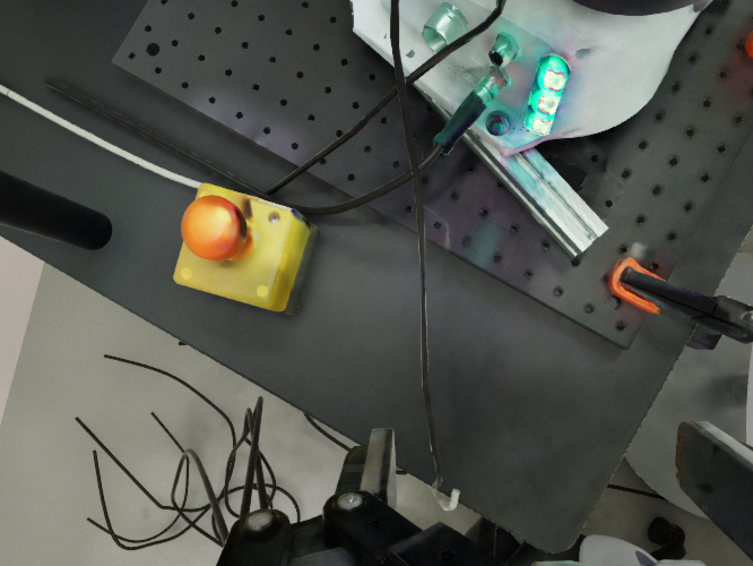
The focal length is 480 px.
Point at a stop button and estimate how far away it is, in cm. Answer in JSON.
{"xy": [233, 239], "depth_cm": 28.8}
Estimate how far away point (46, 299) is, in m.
1.169
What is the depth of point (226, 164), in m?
0.382
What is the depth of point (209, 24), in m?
0.377
